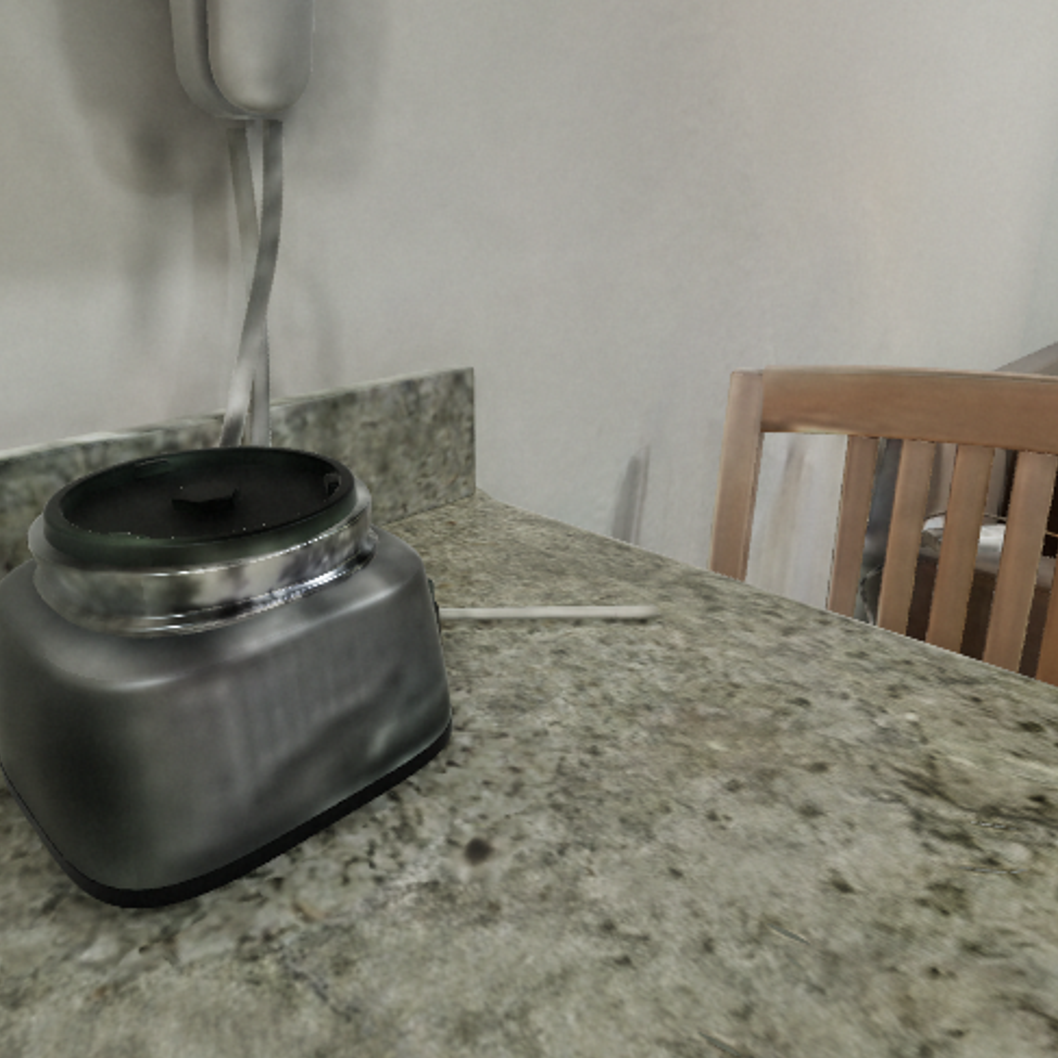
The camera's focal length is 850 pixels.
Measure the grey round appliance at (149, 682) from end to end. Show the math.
Actual span: about 17.9 cm
Edges: (0, 768), (401, 539)
Span in the image = sqrt((401 - 0)^2 + (768 - 539)^2) = 462 px
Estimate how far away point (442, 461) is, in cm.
65.2
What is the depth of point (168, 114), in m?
0.48
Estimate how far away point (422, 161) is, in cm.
60.6
